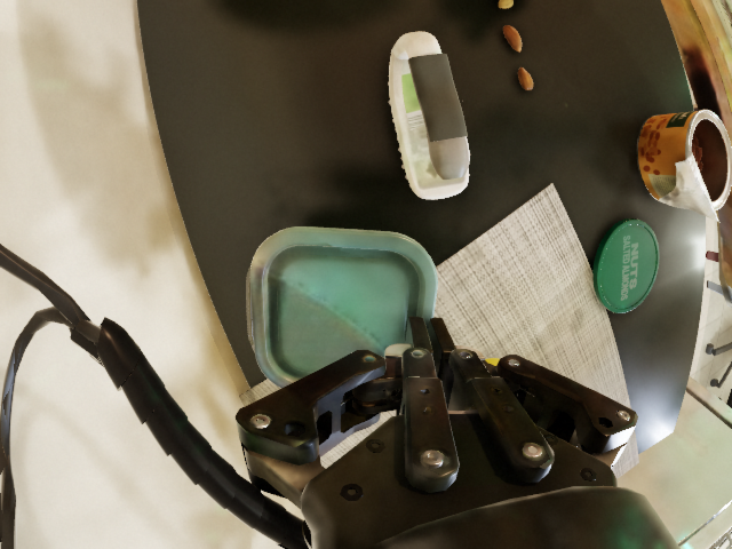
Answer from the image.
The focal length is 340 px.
sensor-to-tin at (662,161) distance: 19.1 centimetres
sensor-to-green round plastic lid at (631,268) distance: 24.2 centimetres
sensor-to-surface at (190,543) distance: 13.7 centimetres
sensor-to-surface at (533,138) distance: 21.9 centimetres
sensor-to-surface at (428,85) distance: 15.2 centimetres
